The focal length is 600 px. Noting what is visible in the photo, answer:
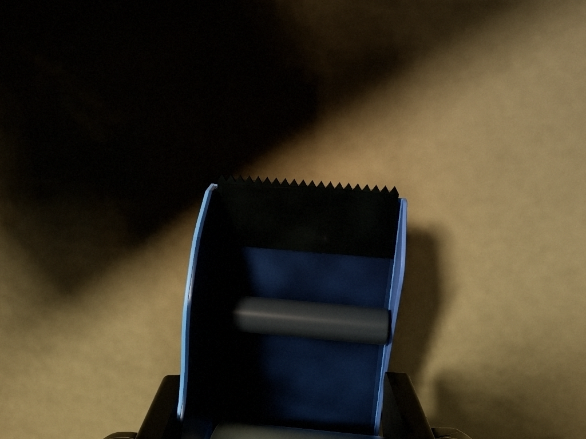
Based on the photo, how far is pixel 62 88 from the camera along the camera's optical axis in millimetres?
208

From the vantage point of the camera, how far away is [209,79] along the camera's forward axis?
0.201 meters

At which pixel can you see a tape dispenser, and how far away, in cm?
(287,369), 18.4 cm

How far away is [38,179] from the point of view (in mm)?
218

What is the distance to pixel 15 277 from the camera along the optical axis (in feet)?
0.752

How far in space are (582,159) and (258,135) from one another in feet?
0.351

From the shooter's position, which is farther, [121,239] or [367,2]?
[121,239]

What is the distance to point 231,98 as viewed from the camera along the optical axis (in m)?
0.202

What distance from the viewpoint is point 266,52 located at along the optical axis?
19.7 cm

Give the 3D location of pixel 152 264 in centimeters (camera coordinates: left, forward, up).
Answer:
(5.2, 22.1, -1.7)

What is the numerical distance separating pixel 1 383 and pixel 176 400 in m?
0.127

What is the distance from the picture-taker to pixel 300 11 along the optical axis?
0.631 feet

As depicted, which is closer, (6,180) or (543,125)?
(543,125)

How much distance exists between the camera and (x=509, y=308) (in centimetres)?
20.9

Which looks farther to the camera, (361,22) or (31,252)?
(31,252)

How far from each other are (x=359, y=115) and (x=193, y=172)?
61 mm

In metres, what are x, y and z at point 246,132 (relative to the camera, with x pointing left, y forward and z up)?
(0.016, 0.204, 0.030)

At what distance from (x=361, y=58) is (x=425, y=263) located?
0.241ft
